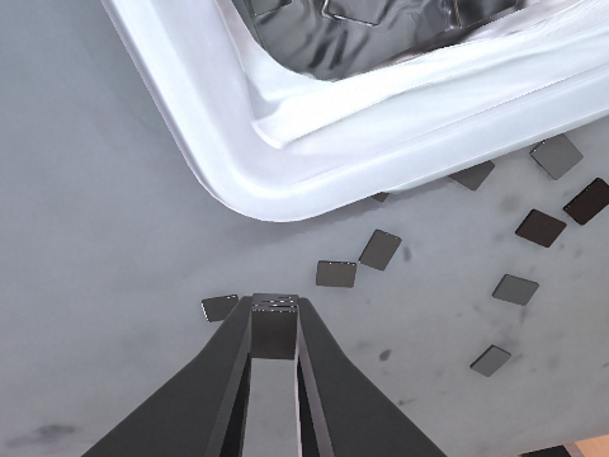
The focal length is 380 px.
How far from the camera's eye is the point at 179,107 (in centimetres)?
9.1

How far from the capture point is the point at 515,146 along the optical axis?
10.3 centimetres

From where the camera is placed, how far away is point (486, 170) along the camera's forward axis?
0.542ft

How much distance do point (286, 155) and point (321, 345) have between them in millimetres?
63

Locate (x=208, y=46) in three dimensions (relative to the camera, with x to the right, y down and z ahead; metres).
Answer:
(-0.028, -0.053, 0.109)

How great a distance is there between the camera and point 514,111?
96 mm

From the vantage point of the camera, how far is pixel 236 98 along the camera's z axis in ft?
0.391

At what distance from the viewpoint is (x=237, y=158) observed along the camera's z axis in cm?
10.3

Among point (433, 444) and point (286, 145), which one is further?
point (286, 145)

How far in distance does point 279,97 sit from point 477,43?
0.066 m

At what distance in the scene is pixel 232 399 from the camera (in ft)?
0.234

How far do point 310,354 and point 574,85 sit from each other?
3.45 inches

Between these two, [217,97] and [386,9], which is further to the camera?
[386,9]

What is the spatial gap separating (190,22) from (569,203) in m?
0.170

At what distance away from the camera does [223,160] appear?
3.83 inches

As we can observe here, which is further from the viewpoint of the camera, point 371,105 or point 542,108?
point 371,105

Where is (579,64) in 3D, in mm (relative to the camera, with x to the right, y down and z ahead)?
(68, -41, 99)

